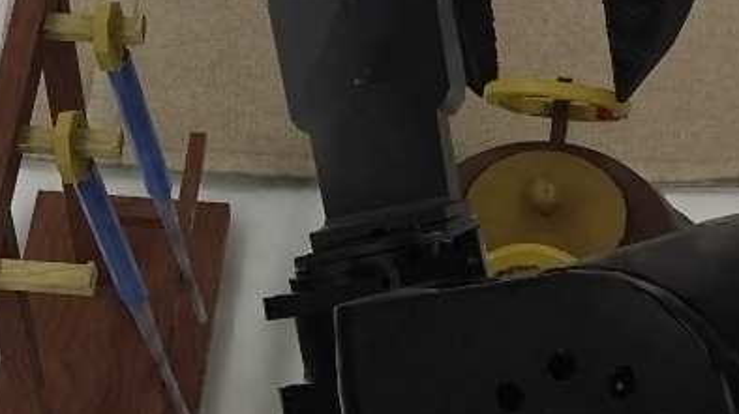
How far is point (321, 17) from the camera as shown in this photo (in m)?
0.699

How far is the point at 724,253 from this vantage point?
0.577m

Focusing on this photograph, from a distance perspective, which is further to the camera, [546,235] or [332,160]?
[546,235]

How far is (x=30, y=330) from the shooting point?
3.170ft

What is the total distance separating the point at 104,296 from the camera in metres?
1.126

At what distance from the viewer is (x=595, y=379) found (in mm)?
537

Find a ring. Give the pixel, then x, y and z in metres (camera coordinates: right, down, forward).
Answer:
[595,102], at (0.084, -0.039, 0.938)

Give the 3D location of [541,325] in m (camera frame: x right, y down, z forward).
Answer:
(0.037, 0.026, 0.545)

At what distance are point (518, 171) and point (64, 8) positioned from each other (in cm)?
19.4

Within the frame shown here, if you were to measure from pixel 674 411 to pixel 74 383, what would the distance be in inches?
23.70

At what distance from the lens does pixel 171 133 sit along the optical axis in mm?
1188

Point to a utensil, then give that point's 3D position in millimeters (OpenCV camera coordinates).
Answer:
[83, 178], at (-106, -10, 925)

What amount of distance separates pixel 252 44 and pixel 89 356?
0.646 feet

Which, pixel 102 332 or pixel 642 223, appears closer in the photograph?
pixel 642 223

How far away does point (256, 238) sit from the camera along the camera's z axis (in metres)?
1.161

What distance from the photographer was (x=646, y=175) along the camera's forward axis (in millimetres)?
1175

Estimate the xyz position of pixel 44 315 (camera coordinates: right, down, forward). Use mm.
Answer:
(-146, 49, 1120)

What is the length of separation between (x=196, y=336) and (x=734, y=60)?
0.304 meters

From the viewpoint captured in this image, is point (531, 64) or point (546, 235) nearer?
point (546, 235)
